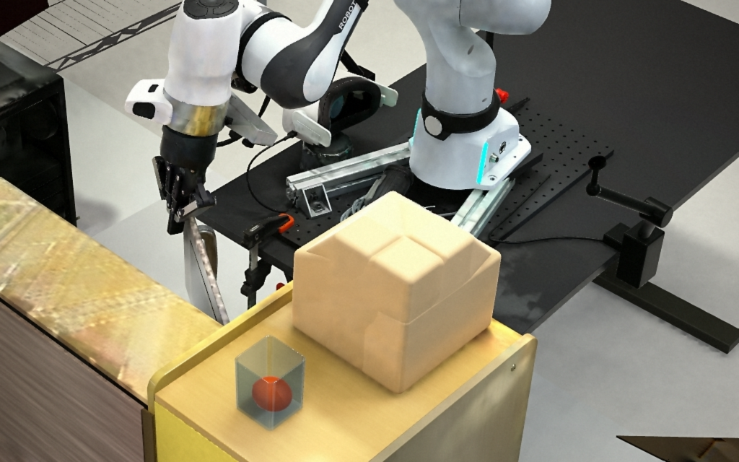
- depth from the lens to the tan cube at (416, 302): 165cm
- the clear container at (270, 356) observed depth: 171cm
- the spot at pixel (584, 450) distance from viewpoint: 307cm
